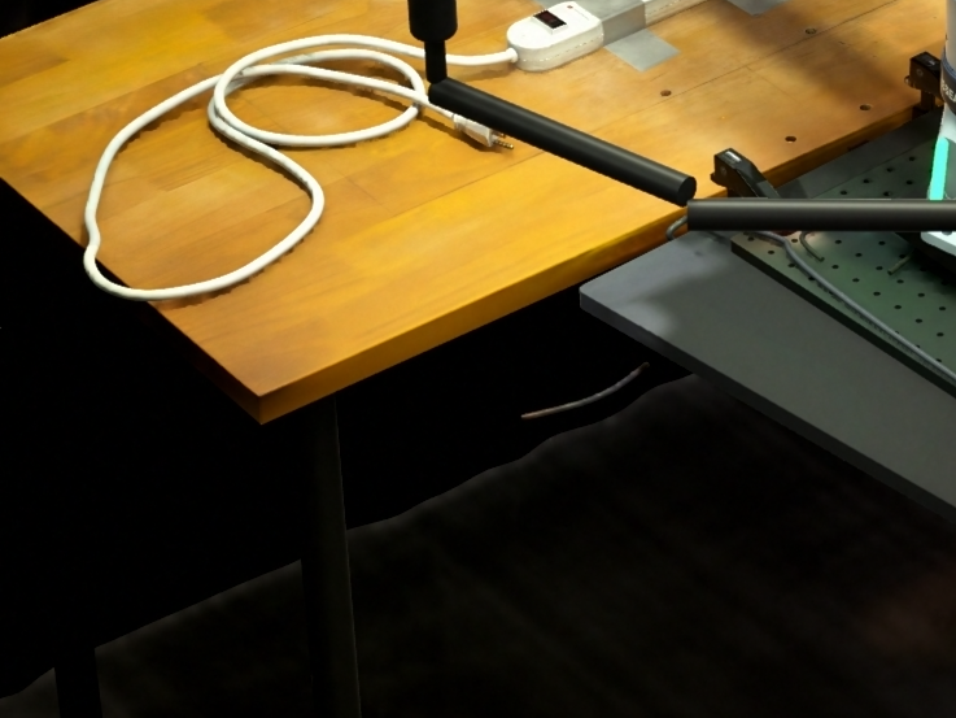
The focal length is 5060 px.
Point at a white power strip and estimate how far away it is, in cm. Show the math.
Pixel: (579, 30)
Edges: (512, 54), (597, 18)
Apparent size = √((597 − 512)² + (54 − 18)²) = 92 px
Physical size ≈ 8.5 cm
Depth = focal length × physical size ÷ apparent size = 5060 × 8.5 ÷ 92 = 467.5 cm
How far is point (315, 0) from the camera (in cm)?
453.4
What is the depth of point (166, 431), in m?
4.897
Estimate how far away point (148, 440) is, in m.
4.891
